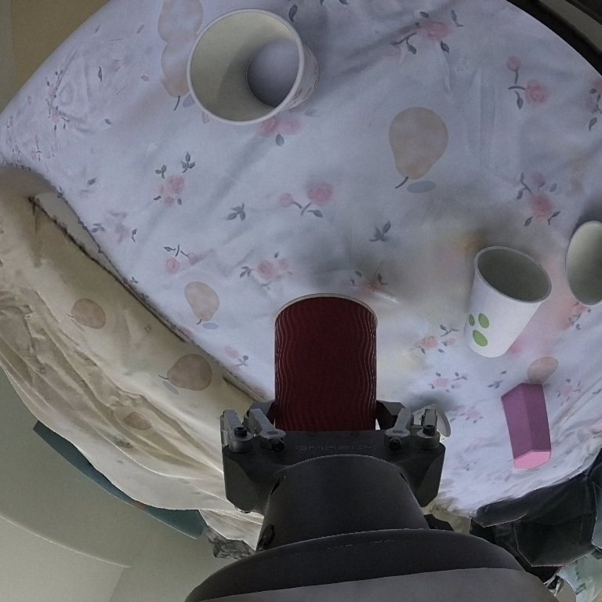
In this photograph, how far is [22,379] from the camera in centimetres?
44.8

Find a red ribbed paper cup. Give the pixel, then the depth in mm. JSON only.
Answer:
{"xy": [315, 342], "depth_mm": 196}

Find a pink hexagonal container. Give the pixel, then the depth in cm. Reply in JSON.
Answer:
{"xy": [523, 444], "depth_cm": 24.8}

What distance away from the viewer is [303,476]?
73 millimetres

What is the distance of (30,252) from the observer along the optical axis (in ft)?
0.855

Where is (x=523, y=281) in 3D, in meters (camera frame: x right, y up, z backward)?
(0.200, 0.018, -0.214)

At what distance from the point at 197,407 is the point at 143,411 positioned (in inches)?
7.33

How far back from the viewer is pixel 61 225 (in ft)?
0.907

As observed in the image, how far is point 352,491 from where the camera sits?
6.0cm

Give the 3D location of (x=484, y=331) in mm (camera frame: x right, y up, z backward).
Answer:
(155, -26, -215)

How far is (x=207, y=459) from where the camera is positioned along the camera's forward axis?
0.511 metres

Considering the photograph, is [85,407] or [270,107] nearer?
[270,107]

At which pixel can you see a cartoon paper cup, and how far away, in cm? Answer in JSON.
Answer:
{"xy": [246, 60], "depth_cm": 15.9}

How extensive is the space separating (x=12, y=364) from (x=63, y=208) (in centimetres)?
42.9

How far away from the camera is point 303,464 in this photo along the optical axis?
3.20 inches

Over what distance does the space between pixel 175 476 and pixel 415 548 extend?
0.773 metres

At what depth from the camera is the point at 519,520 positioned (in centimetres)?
52.4

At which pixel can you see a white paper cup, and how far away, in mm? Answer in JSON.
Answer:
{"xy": [492, 299], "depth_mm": 190}

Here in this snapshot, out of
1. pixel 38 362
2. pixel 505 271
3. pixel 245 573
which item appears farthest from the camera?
pixel 38 362

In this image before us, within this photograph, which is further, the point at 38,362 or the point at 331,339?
the point at 38,362

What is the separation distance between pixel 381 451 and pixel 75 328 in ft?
1.383
